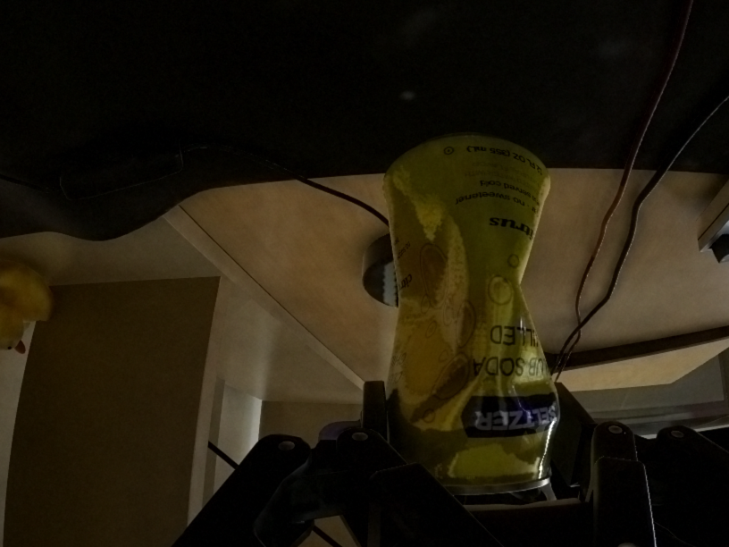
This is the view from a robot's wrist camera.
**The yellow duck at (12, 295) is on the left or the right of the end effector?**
left

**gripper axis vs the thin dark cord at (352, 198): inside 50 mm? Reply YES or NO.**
NO.

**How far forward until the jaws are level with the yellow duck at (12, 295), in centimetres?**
16.9

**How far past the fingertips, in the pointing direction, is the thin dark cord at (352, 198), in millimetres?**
94

